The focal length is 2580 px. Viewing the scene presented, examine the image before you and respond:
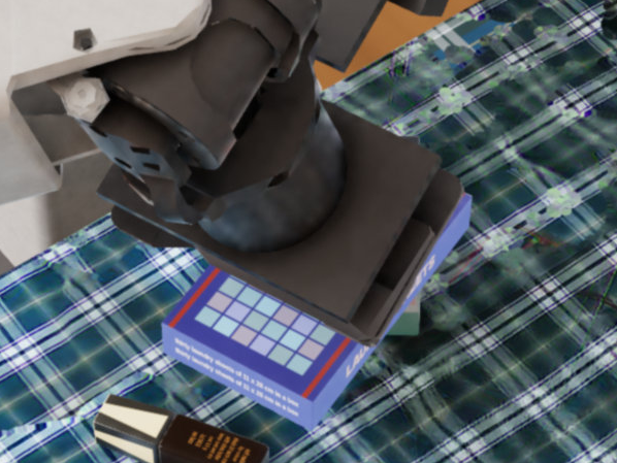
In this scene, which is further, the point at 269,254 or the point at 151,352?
the point at 151,352

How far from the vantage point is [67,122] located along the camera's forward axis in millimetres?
808

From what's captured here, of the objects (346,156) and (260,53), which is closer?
(260,53)

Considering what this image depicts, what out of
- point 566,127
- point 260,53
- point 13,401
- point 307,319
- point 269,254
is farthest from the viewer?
point 566,127

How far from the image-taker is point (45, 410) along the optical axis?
3.549 feet

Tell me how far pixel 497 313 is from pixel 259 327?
0.625ft

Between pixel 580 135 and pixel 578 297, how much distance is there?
93 millimetres

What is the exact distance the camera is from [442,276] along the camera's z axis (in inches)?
44.27

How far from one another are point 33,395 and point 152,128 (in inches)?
13.91

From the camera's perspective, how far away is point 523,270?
1126 mm

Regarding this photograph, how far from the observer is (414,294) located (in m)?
0.981

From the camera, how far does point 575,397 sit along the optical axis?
108.4 centimetres

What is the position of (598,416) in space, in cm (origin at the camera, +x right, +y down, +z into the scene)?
(12.2, 7.7, 107.8)

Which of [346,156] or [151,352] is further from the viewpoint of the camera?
[151,352]

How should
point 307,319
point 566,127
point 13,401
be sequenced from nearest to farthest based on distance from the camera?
point 307,319
point 13,401
point 566,127

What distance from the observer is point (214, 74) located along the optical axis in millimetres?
750

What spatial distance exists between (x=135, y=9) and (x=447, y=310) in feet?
1.349

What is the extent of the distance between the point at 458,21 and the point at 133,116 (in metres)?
0.488

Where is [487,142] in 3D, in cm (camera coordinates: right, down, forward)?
(8.1, -4.0, 117.2)

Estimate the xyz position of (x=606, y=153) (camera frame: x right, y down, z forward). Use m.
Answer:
(0.135, -0.036, 1.168)

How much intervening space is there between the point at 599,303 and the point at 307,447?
0.479 ft

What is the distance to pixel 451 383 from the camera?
1.089 m

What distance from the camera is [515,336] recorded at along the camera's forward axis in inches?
43.51
